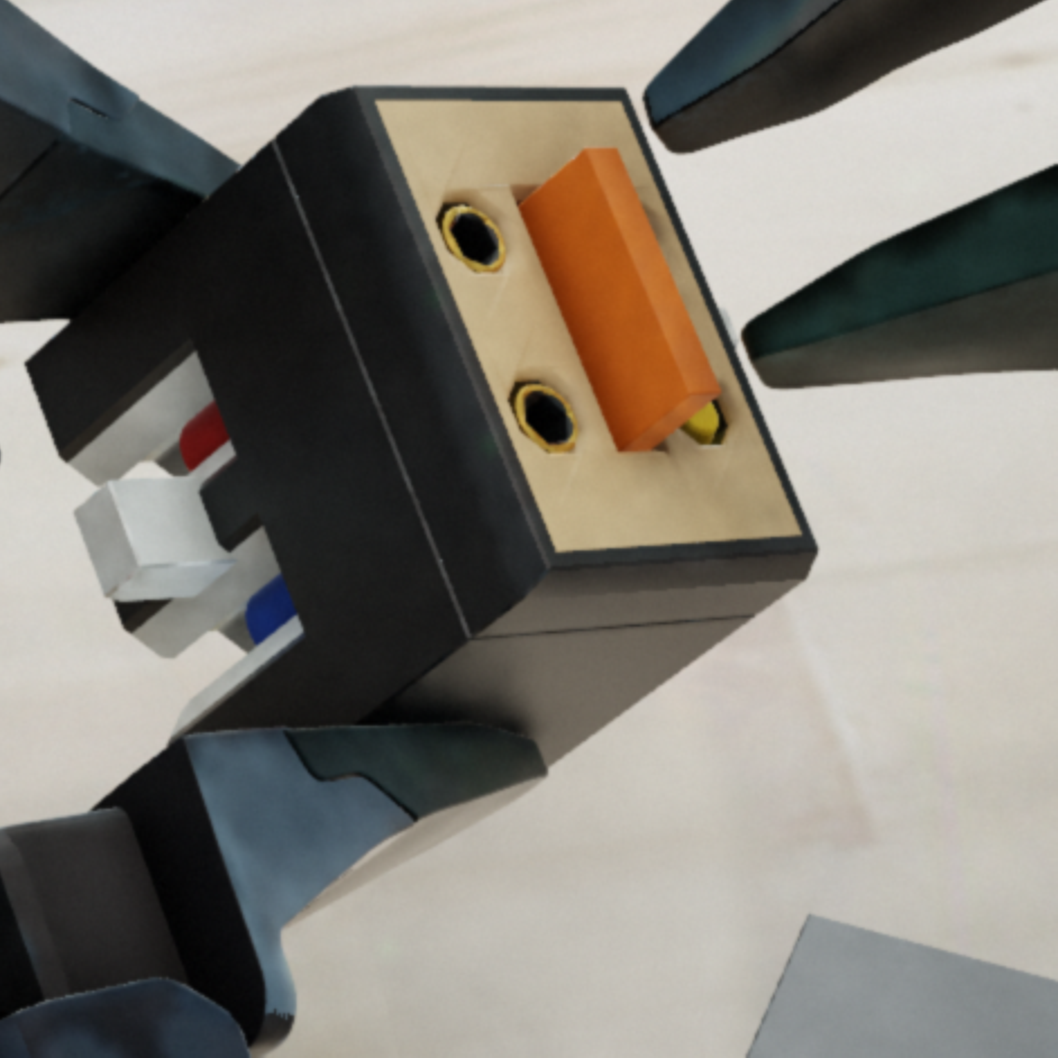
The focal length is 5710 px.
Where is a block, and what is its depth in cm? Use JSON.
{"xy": [508, 598], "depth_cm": 54.4}
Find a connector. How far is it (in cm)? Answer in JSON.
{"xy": [542, 416], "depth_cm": 55.6}
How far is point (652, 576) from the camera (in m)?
0.553
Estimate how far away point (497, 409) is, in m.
0.548
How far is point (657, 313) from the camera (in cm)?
55.3
